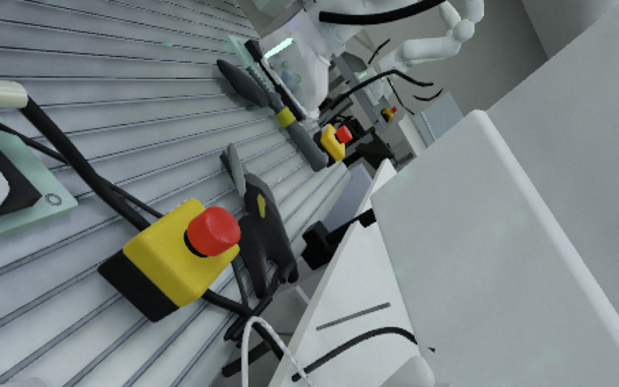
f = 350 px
- camera depth of the spot at column 293, row 132 (cm): 82
- farther object (the spot at column 115, row 22 | the spot at column 186, row 274): spot at column 115, row 22
- deeper object, the spot at column 15, row 12 vs the spot at column 97, row 38: spot at column 97, row 38
- measured distance the spot at column 71, row 49 to the spot at column 15, row 12 (cm): 5
- camera-to-spot at column 77, row 120 distance (cm): 41
